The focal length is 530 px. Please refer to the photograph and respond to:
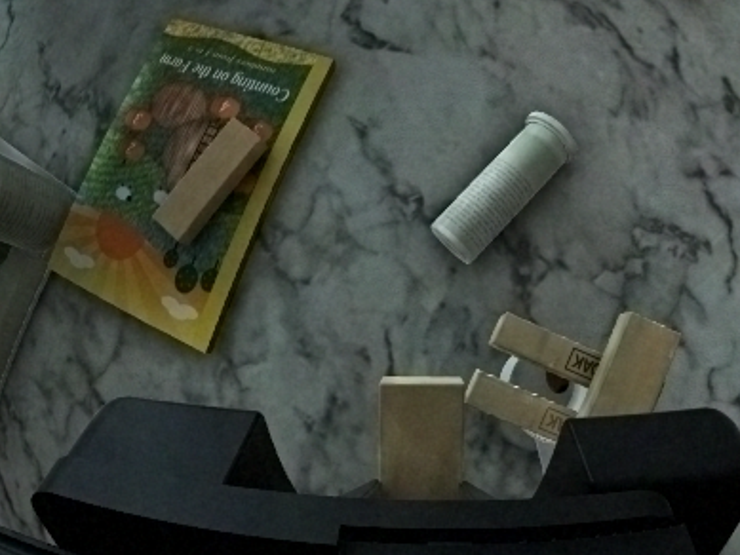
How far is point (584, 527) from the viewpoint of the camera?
0.123ft

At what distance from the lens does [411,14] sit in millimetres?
313

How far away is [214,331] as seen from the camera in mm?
292

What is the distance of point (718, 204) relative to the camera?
0.877 ft

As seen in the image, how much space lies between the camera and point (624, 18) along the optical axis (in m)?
0.29

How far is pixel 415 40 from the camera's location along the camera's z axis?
0.31 m

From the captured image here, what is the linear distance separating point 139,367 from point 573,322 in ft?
0.84

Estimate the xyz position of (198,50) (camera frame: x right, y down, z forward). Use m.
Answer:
(-0.117, -0.149, 0.319)

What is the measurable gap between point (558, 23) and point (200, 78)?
0.23m

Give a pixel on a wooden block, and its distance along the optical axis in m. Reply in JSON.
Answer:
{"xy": [415, 409], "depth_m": 0.149}

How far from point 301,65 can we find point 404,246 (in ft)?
0.43

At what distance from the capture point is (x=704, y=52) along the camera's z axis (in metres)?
0.28

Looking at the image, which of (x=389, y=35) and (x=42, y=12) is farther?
(x=42, y=12)

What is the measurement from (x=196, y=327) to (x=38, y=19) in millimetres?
326

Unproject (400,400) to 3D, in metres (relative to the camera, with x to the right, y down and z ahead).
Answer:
(0.008, 0.035, 0.149)

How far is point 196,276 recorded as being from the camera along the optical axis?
0.30m

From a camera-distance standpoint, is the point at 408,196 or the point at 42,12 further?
the point at 42,12

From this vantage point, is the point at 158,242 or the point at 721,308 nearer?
the point at 721,308
